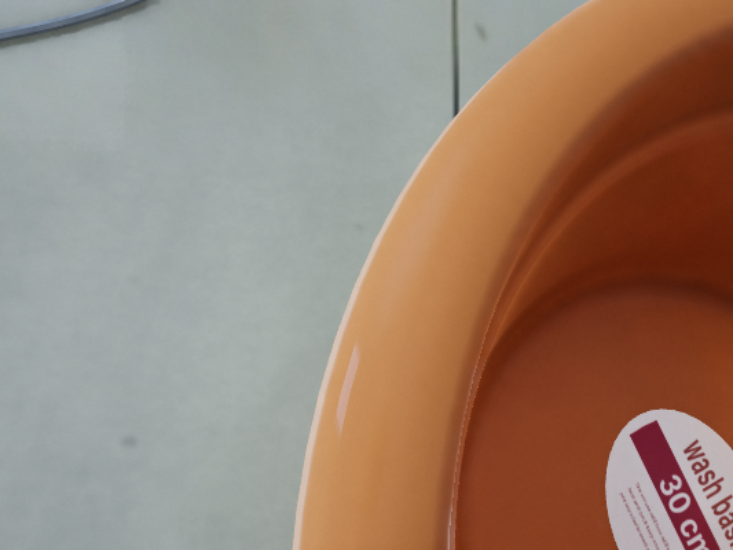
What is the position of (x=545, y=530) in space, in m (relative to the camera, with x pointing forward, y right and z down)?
(0.212, 0.061, 0.087)

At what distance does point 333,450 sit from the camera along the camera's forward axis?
9.8cm

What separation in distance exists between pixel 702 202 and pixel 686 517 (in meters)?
0.113

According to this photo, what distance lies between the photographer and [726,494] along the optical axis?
0.227 m

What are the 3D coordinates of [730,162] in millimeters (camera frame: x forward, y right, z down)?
(189, 112, -34)

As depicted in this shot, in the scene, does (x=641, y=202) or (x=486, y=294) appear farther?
(x=641, y=202)

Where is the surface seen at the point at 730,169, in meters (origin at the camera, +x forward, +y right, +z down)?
(0.193, 0.114, -0.033)

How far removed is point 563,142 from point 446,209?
28 mm

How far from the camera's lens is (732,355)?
0.244 m

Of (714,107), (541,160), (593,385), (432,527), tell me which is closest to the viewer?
(432,527)

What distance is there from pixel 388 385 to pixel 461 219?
0.032 meters

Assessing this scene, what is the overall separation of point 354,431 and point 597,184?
0.095 metres

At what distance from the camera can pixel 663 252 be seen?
23.5cm

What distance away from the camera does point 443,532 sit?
0.318 feet

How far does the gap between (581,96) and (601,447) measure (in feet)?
0.484

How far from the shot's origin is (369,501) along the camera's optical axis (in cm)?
9.5

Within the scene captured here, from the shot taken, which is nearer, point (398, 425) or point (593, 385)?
point (398, 425)

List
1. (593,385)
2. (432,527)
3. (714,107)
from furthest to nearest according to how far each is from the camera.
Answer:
(593,385) > (714,107) > (432,527)

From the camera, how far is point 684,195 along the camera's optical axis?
0.201 meters

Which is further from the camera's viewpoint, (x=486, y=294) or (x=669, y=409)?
(x=669, y=409)

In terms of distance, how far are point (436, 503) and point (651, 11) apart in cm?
10.8

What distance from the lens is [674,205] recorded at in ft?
0.673

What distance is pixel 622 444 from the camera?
0.736ft
